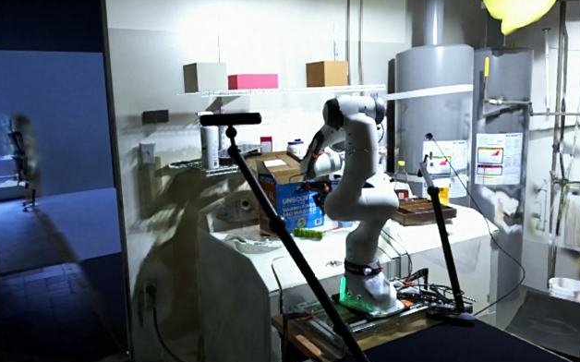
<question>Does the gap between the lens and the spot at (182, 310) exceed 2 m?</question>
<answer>yes</answer>
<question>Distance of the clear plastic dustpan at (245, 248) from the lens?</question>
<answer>1.80 m</answer>
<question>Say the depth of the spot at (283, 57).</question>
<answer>2.61 m</answer>
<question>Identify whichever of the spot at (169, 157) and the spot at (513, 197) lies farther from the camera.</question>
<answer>the spot at (513, 197)</answer>
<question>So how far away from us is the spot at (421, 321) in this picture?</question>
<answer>1.53 m</answer>
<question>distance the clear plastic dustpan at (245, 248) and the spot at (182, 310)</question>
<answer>0.89 m</answer>
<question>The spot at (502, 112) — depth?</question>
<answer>3.14 m</answer>
